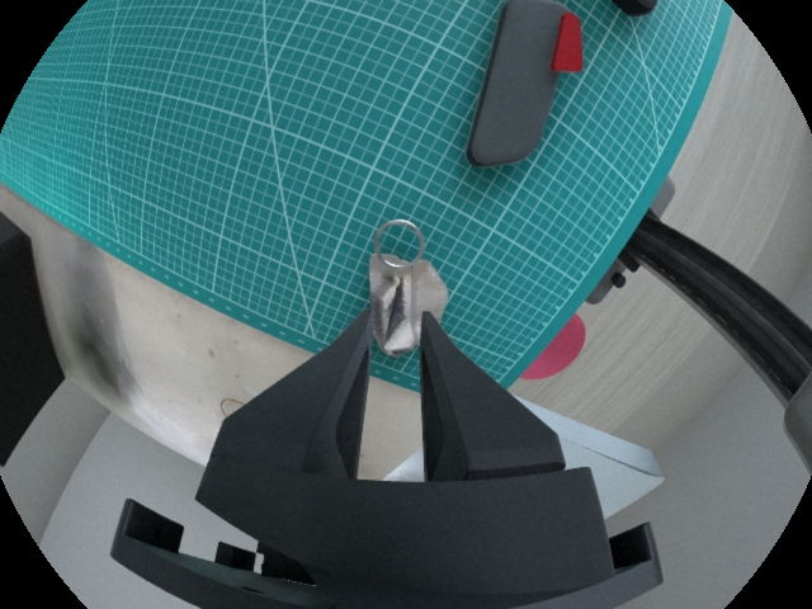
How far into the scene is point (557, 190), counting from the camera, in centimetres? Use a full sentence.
The picture puts point (557, 190) at a depth of 10.1 centimeters.
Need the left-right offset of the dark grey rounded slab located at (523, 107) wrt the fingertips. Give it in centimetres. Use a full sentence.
To line the gripper up with the dark grey rounded slab located at (523, 107), it needs to move 4.1 centimeters right.
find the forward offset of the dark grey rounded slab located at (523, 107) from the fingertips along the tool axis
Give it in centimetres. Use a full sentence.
The gripper's remaining advance to be level with the dark grey rounded slab located at (523, 107) is 1.0 centimeters.
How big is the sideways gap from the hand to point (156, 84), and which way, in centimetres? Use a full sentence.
Measured left/right from the fingertips, point (156, 84) sits 10.1 centimeters left.
